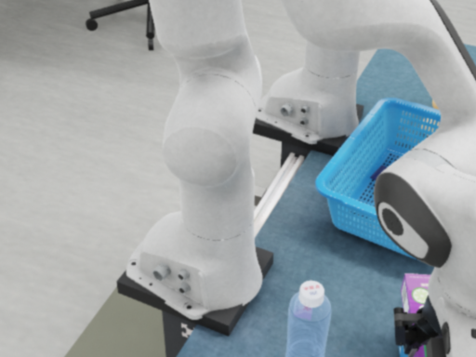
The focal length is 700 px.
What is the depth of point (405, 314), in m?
0.832
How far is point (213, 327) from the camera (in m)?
1.078
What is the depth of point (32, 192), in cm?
244.8
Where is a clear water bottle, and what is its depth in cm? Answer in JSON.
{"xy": [307, 346], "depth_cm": 94.1}
